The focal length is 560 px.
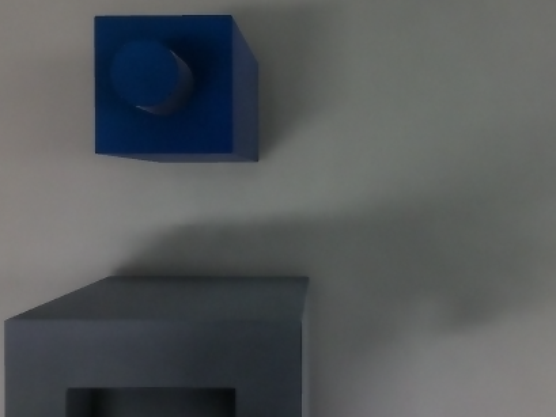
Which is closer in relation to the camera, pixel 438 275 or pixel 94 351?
pixel 94 351

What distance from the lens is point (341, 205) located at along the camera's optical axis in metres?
0.246

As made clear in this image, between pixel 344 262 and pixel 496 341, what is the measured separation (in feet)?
0.250

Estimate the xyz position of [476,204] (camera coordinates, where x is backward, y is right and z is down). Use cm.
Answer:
(-24.1, 8.8, -0.2)

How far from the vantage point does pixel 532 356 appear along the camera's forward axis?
0.792 ft

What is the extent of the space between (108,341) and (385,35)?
0.167m

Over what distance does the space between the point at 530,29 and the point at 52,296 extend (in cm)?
24.4

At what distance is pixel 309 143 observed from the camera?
0.246 metres

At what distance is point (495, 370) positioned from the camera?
0.797 ft

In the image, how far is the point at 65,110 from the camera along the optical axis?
0.835 ft

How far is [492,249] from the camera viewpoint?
0.790 ft

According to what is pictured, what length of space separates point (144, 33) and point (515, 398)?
8.43 inches

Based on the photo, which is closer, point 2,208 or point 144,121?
point 144,121

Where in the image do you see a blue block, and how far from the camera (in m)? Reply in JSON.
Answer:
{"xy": [147, 91], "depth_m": 0.161}

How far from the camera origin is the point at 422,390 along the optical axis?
246 mm

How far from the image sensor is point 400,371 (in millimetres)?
247

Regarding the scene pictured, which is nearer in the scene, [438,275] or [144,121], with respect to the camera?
[144,121]

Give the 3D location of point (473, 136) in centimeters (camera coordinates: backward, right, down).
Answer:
(-23.9, 8.7, -3.2)
